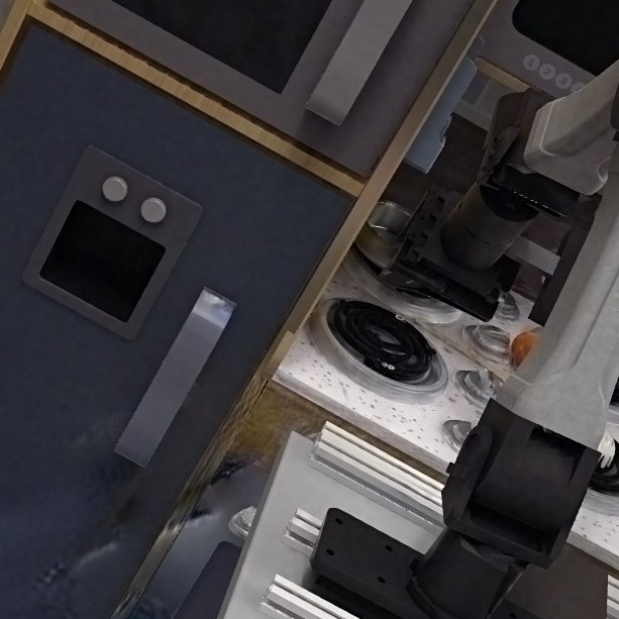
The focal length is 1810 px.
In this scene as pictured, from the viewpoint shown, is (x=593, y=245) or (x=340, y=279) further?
(x=340, y=279)

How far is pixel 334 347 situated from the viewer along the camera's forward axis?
154.0 cm

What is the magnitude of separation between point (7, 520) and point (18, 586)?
0.07 metres

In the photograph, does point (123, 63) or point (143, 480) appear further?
point (143, 480)

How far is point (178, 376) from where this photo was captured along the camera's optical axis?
1.48 metres

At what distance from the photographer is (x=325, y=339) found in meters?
1.55

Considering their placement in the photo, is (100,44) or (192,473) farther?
(192,473)

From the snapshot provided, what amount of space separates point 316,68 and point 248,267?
0.587 feet

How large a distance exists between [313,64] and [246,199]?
0.13 meters

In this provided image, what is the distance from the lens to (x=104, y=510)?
1.59 m

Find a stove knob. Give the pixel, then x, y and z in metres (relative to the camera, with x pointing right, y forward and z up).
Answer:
[490, 386], at (0.160, 1.608, -0.068)

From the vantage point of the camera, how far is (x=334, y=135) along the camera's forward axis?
1.41 m

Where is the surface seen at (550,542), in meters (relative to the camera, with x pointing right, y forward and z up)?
(0.162, 1.219, -0.157)

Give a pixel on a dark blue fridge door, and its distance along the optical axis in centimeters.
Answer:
[165, 302], 149.7 centimeters

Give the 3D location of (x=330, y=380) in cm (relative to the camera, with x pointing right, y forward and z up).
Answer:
(1.8, 151.7, -5.9)

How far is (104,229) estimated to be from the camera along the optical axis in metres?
1.53

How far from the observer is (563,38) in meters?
1.58

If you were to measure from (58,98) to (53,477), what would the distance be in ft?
1.15

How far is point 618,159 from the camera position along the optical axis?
1.21m
